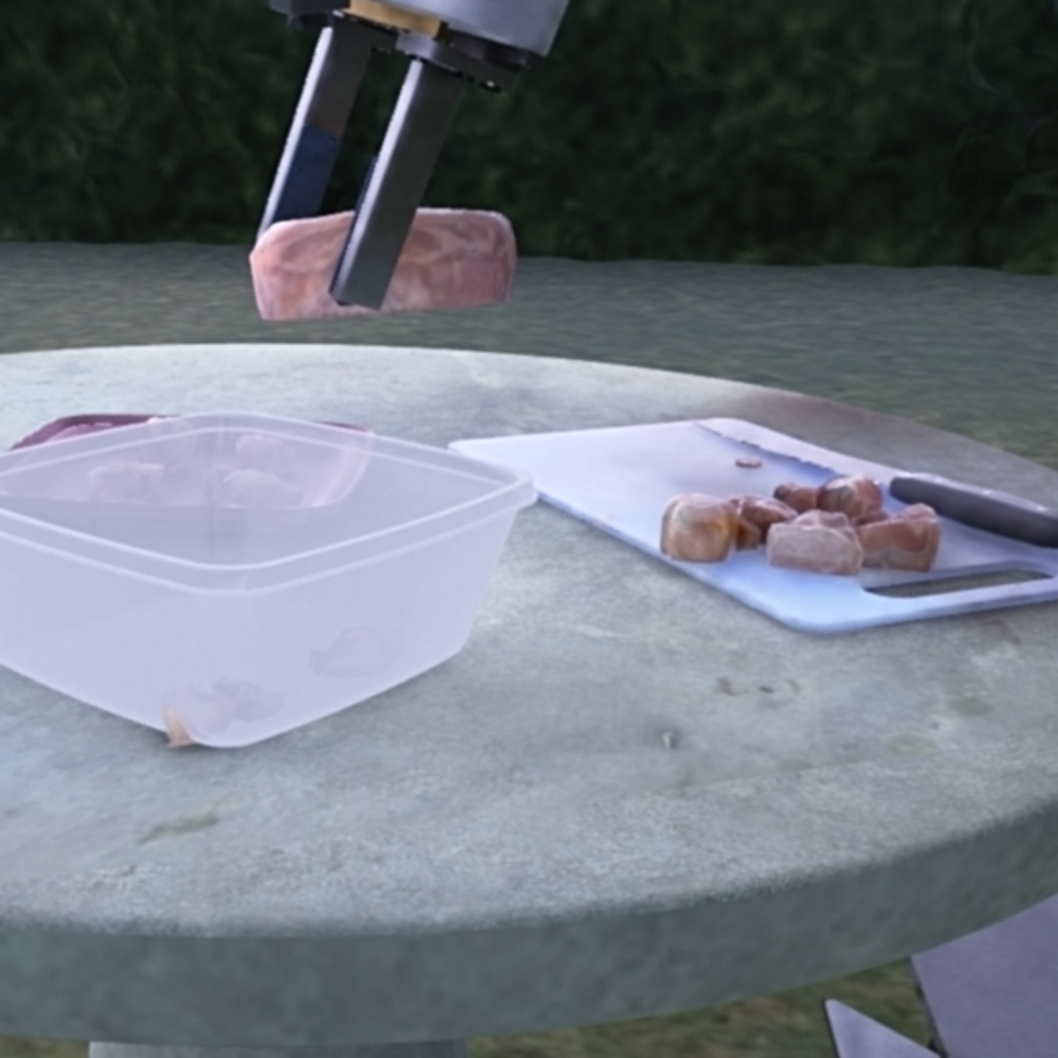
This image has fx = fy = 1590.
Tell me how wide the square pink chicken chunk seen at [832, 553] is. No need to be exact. ~4 cm
